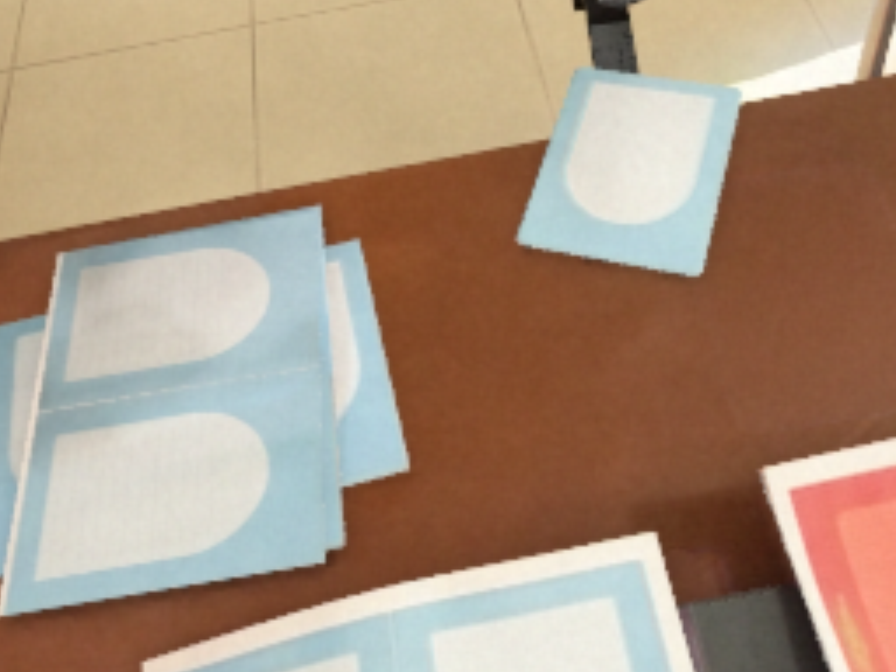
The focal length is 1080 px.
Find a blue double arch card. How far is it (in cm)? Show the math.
Pixel: (176, 495)
Edge pixels: (21, 514), (321, 464)
Size in pixels = sqrt((321 - 21)^2 + (514 - 464)^2) = 304 px
Physical size: about 13.6 cm
Depth = focal length * physical size / size in pixels = 1080 * 13.6 / 304 = 48.3 cm
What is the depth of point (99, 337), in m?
0.540
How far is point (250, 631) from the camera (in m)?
0.422
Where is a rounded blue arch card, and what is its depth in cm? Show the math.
Pixel: (617, 197)
Edge pixels: (546, 148), (720, 186)
Size in pixels = sqrt((720 - 546)^2 + (186 - 148)^2) = 178 px
Physical size: about 9.8 cm
Depth = focal length * physical size / size in pixels = 1080 * 9.8 / 178 = 59.5 cm
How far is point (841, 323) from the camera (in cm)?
51.2
